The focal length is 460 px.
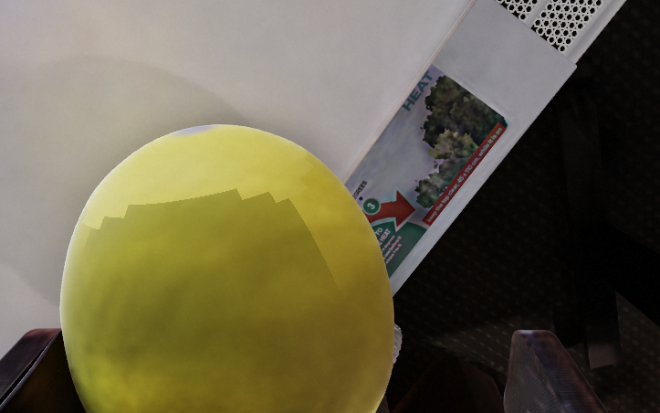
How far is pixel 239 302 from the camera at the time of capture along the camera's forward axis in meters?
0.070

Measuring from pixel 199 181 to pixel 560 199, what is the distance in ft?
3.301

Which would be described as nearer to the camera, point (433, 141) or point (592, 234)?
point (433, 141)

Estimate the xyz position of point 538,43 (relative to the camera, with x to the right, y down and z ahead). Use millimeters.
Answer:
(123, -96, 273)

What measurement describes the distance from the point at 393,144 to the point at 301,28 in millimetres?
188

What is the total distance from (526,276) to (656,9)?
56.3 centimetres

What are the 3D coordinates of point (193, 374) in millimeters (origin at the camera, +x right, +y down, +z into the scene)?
(-21, 25, 71)

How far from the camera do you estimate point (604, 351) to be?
3.210 feet

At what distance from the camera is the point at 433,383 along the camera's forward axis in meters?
1.035

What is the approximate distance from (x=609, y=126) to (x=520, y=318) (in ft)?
1.465

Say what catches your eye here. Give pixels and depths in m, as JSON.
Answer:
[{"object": "yellow lemon", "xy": [213, 252], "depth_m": 0.071}]

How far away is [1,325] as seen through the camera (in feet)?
0.453

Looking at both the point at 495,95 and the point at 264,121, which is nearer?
the point at 264,121

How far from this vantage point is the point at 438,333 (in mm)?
1050

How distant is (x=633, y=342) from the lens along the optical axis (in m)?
1.063

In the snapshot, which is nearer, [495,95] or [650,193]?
[495,95]

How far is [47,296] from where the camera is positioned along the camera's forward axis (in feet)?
0.442

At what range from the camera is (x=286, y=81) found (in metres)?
0.114
